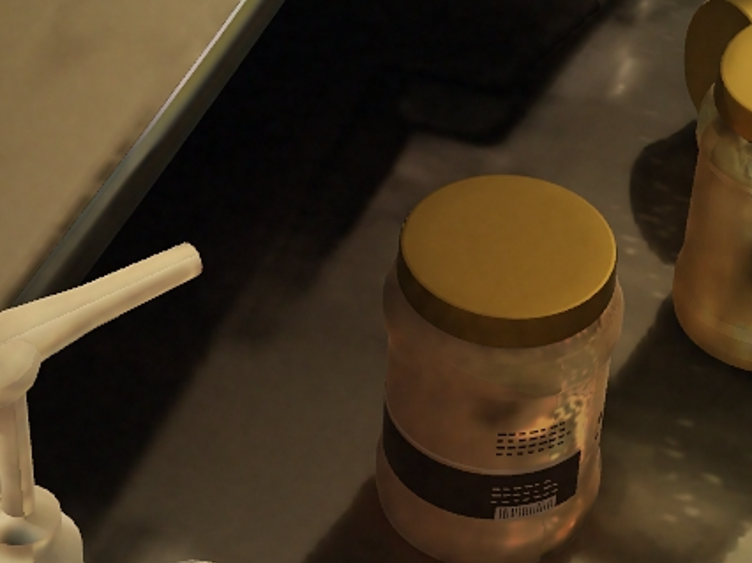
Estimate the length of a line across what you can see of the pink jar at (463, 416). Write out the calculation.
Physical size ≈ 9.5 cm
Opposite edges: (383, 409), (601, 428)
Size in the image = √((601 − 383)² + (428 − 409)²) = 219 px
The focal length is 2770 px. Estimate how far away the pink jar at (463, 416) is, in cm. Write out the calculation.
Distance = focal length × physical size ÷ size in the image = 2770 × 9.5 ÷ 219 = 120.2 cm
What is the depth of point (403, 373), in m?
1.17
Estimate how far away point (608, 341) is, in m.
1.16
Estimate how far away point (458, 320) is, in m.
1.12
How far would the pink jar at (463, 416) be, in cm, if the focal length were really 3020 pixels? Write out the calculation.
Distance = focal length × physical size ÷ size in the image = 3020 × 9.5 ÷ 219 = 131.0 cm
